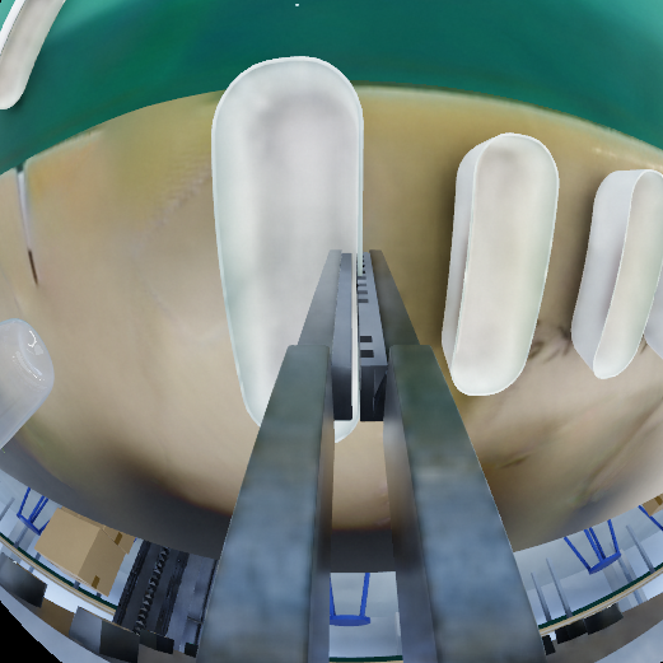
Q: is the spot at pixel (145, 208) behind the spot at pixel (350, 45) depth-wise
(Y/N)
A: Y
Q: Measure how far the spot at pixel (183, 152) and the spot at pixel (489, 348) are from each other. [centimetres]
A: 18.1 cm
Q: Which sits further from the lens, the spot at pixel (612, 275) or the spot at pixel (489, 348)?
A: the spot at pixel (489, 348)
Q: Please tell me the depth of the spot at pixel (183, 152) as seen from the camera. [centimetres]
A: 12.7 cm
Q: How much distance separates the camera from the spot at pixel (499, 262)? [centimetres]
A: 13.7 cm
